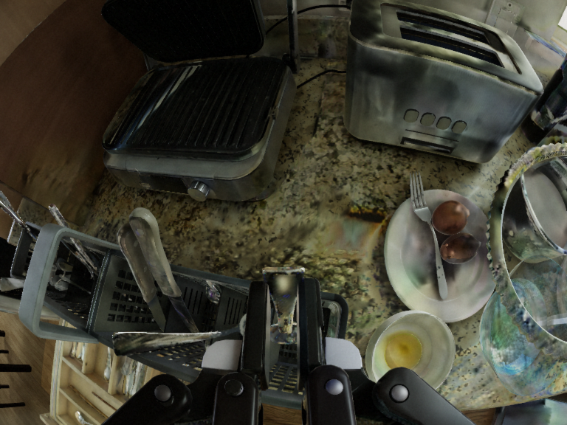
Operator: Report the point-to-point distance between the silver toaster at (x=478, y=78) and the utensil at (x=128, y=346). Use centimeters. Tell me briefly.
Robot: My estimate is 44.9 centimeters.
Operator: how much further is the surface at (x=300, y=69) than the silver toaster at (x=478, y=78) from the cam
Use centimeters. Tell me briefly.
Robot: About 28.6 centimeters further away.
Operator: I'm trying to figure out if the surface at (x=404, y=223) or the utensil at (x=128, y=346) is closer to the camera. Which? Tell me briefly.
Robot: Should be the utensil at (x=128, y=346).
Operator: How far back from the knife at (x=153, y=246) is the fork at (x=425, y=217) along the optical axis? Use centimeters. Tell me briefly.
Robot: Depth difference is 14.2 centimeters.
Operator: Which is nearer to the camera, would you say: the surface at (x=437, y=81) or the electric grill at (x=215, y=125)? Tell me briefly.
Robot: Pretty sure it's the surface at (x=437, y=81).
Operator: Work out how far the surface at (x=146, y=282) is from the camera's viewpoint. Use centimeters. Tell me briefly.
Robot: Somewhere near 21.4 centimeters.
